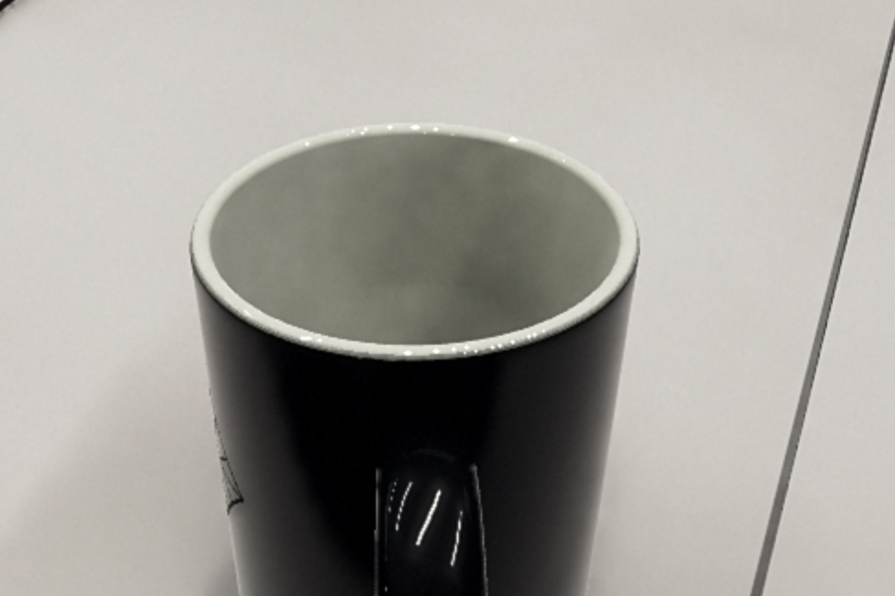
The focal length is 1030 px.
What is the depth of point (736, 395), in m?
0.289
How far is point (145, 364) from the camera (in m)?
0.291
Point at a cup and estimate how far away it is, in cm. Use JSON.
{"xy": [470, 334], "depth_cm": 24.8}
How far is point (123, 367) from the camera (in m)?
0.290
